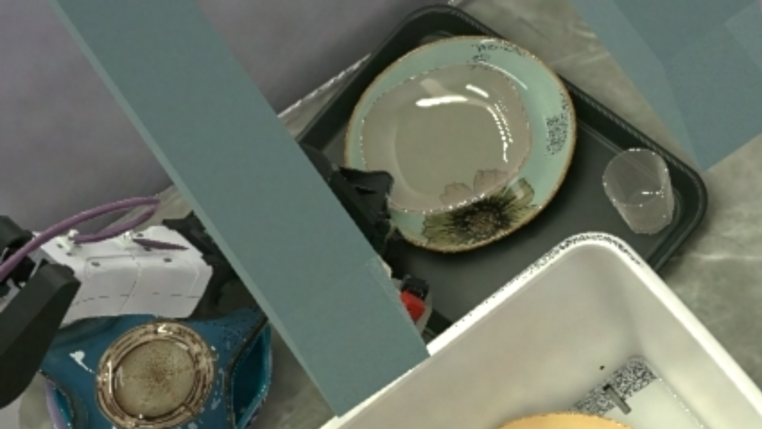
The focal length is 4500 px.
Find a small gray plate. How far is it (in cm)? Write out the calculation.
Location: (443, 124)
Edge pixels: (364, 165), (527, 111)
Size in pixels = sqrt((527 - 364)^2 + (165 - 111)^2) = 172 px
Actual size ≈ 14.9 cm
Depth = focal length * actual size / size in pixels = 4500 * 14.9 / 172 = 389.8 cm
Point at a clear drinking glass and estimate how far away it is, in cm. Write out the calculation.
Location: (649, 198)
Edge pixels: (619, 154), (666, 224)
Size in pixels = sqrt((666 - 619)^2 + (224 - 154)^2) = 84 px
Actual size ≈ 7.6 cm
Depth = focal length * actual size / size in pixels = 4500 * 7.6 / 84 = 407.1 cm
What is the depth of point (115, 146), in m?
3.923
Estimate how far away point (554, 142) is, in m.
3.897
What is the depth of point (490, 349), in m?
3.703
